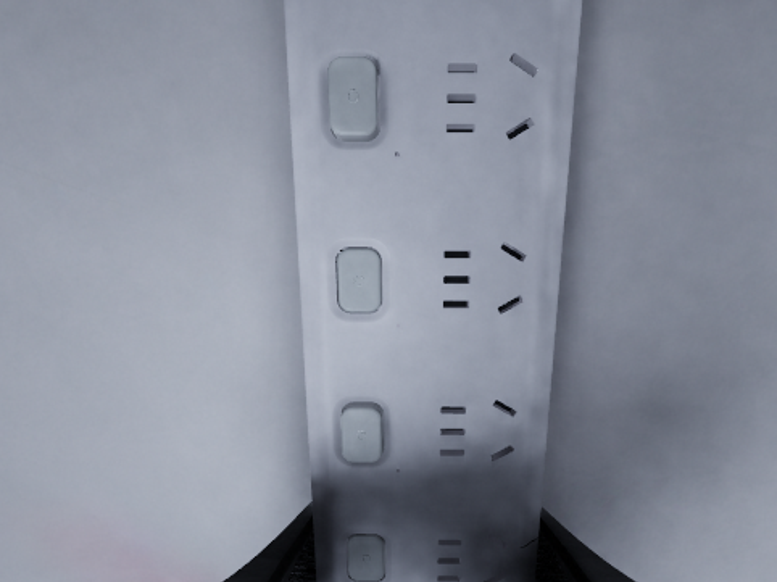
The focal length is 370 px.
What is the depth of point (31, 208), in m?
0.121
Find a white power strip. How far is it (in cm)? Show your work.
Pixel: (461, 195)
Edge pixels: (301, 302), (557, 302)
Size in the image = 557 - 301 = 256 px
Real size ≈ 6.8 cm
Depth = focal length · real size / size in the image = 370 · 6.8 / 256 = 9.8 cm
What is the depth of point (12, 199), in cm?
12.0
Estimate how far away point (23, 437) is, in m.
0.137
